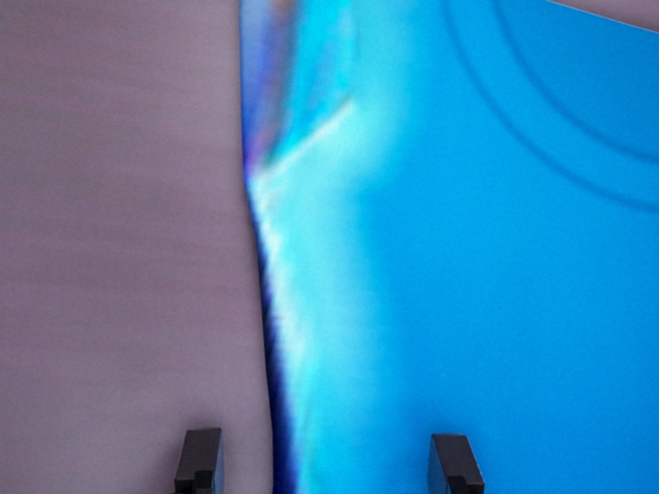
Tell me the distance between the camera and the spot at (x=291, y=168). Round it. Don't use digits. nineteen centimetres
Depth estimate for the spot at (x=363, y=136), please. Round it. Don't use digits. nineteen centimetres
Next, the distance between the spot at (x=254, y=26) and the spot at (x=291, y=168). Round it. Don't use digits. four centimetres
